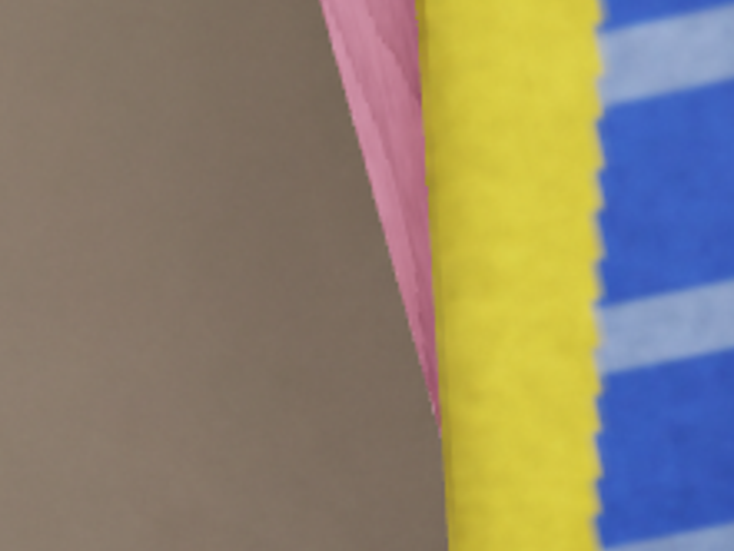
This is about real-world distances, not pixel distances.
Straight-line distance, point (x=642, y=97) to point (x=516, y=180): 15 mm.
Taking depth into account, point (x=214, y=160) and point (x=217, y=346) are 36 mm apart.
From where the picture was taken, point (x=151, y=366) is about 259 mm away.
